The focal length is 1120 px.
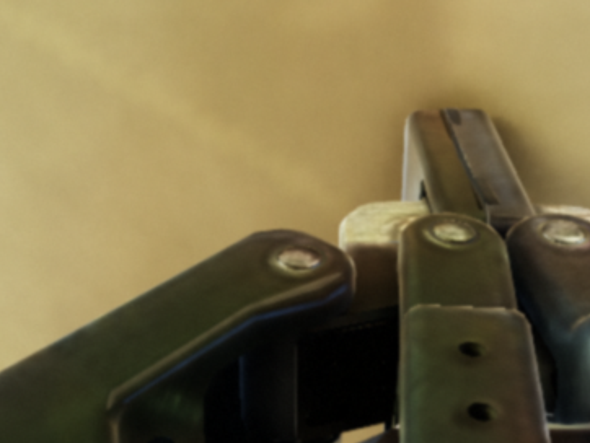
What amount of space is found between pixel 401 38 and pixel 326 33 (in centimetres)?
1.2

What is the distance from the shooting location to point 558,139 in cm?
16.4

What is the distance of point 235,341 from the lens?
10.9 cm

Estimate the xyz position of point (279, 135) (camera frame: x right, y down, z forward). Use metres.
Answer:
(-0.002, -0.014, 0.179)

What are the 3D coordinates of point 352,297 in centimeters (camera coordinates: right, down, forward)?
(0.6, 0.8, 12.1)

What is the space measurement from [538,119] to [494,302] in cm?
5.7

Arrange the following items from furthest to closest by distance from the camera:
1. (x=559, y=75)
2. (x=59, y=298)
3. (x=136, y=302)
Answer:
(x=59, y=298), (x=559, y=75), (x=136, y=302)

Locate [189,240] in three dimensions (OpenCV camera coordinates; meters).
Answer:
(-0.018, 0.003, 0.193)

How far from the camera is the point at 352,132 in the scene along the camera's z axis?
175 mm

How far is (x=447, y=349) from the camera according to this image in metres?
0.10

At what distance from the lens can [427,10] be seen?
0.16 m

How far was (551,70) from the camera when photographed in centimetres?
16.0

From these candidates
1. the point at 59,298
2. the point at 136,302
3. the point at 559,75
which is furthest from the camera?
the point at 59,298

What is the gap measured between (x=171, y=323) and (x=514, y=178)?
5.5 cm

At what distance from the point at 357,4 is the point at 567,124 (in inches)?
1.39

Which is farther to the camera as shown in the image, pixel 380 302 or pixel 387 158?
pixel 387 158

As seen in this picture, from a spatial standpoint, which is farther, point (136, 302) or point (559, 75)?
point (559, 75)

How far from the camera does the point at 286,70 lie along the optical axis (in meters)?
0.17

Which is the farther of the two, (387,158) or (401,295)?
(387,158)

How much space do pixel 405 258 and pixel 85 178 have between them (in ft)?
0.29

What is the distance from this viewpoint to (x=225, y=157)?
0.18m

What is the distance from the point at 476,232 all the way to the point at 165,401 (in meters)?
0.04

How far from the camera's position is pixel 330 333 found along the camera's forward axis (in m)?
0.12
